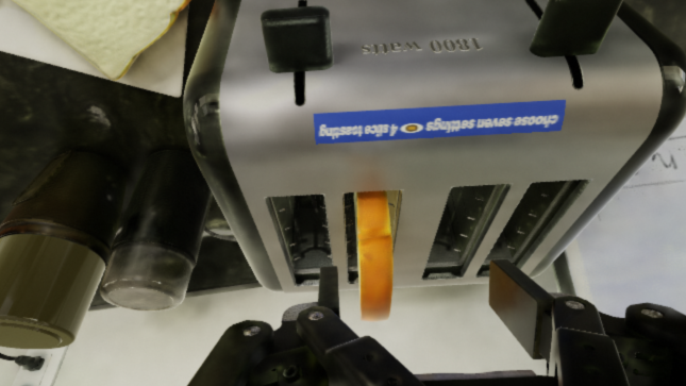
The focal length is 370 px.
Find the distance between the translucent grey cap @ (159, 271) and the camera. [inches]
The distance between the lens and the translucent grey cap @ (159, 271) is 14.3 in.
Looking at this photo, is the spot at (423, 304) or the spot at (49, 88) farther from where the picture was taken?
In this photo, of the spot at (423, 304) and the spot at (49, 88), the more distant one is the spot at (423, 304).
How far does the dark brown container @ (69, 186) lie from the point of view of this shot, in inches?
The distance from the camera to the dark brown container @ (69, 186) is 15.8 in.
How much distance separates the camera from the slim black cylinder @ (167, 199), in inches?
From the lens, the slim black cylinder @ (167, 199) is about 15.9 in away.
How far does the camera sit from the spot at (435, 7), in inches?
The spot at (435, 7) appears at a camera distance of 8.9 in.
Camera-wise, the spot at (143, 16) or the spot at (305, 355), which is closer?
From the camera's viewpoint, the closer of the spot at (143, 16) and the spot at (305, 355) is the spot at (305, 355).
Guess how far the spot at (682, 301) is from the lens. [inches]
The spot at (682, 301) appears at a camera distance of 13.7 in.
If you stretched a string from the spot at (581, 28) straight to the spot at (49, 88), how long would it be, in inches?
The Euclidean distance from the spot at (581, 28) to the spot at (49, 88) measures 18.1 in.
